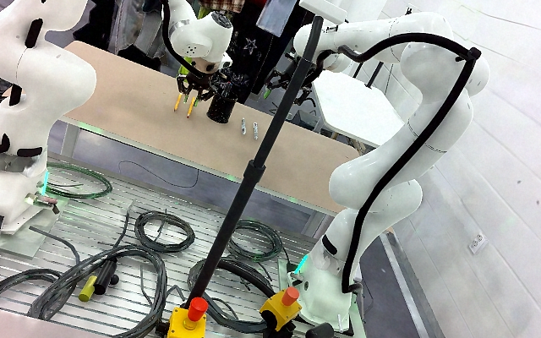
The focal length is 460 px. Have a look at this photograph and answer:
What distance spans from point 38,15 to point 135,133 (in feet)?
1.58

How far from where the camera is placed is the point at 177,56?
4.448ft

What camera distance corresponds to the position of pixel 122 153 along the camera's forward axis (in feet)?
9.49

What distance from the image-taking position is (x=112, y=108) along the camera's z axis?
1.39 meters

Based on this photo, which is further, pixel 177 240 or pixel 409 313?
pixel 409 313

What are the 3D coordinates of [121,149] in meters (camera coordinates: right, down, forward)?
(-0.946, -0.121, 2.922)

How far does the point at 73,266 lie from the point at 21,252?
0.352 feet

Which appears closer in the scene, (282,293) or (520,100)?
(282,293)

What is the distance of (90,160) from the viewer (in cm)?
269.8

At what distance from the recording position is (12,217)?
3.290 feet

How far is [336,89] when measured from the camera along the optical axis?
108.15 inches

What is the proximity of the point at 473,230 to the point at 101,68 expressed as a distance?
2137mm

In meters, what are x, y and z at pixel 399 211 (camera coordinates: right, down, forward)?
(0.316, 0.105, 1.129)

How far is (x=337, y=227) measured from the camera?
116.1cm

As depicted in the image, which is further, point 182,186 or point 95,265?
point 182,186

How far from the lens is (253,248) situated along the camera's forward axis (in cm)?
133.7

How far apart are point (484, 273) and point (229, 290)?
1.80m
